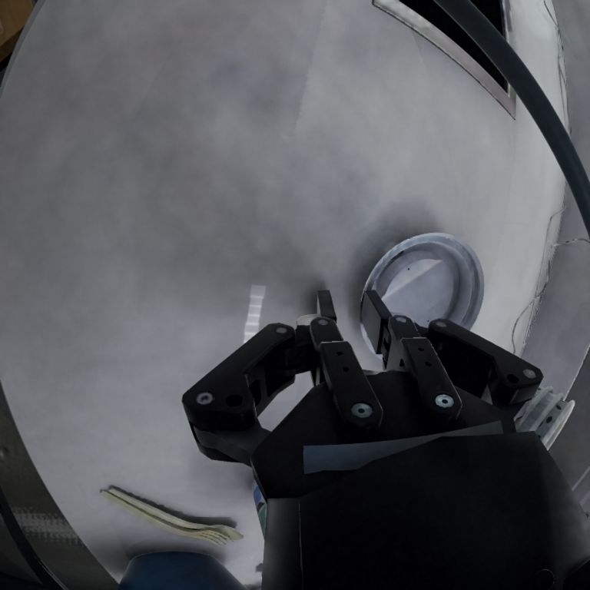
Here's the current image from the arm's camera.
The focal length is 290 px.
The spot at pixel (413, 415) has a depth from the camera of 7.6 centimetres.
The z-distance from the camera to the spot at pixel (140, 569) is 17.2 centimetres.
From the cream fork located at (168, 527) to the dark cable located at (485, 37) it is 35.1 centimetres.
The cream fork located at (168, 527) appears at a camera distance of 18.0 centimetres.
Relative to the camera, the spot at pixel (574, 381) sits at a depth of 25.7 centimetres.
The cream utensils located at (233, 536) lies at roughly 22.0 centimetres from the camera.
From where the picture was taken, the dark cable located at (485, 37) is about 4.3 centimetres away.
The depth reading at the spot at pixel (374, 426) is 6.8 centimetres.
